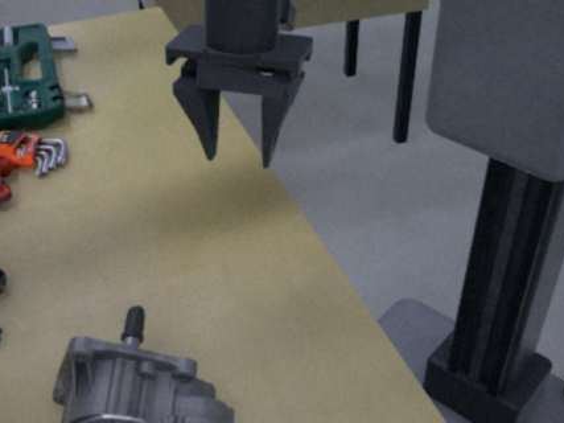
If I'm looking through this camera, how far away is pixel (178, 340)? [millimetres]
The depth is 680 mm.
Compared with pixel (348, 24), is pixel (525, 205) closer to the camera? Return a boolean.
True
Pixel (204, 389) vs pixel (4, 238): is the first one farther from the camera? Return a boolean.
False
